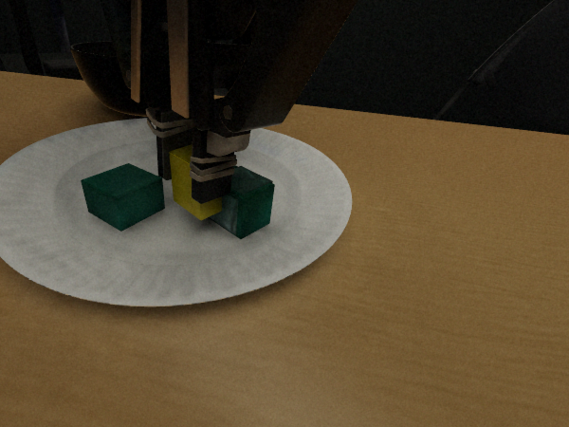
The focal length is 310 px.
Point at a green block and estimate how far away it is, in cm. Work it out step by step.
Position in the image: (137, 191)
Endpoints: (88, 210), (162, 183)
Apparent size = √((162 - 88)² + (210 - 183)²) = 79 px
True size ≈ 4.8 cm
Depth = focal length × true size / apparent size = 310 × 4.8 / 79 = 18.8 cm
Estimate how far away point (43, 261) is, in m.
0.142
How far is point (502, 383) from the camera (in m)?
0.121
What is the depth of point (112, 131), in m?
0.266
